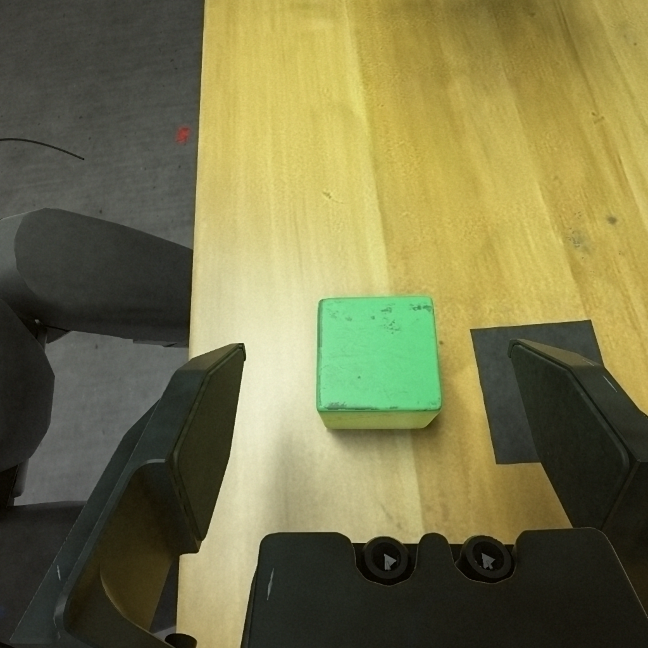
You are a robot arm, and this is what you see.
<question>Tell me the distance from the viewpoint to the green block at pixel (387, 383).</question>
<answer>14.1 centimetres</answer>
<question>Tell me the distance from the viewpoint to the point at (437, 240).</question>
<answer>20.5 centimetres</answer>
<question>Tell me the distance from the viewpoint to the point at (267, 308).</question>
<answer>19.9 centimetres</answer>
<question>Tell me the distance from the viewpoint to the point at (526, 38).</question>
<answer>24.9 centimetres</answer>
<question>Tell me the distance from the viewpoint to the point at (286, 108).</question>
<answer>24.3 centimetres</answer>
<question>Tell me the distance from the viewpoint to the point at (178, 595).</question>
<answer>16.0 centimetres</answer>
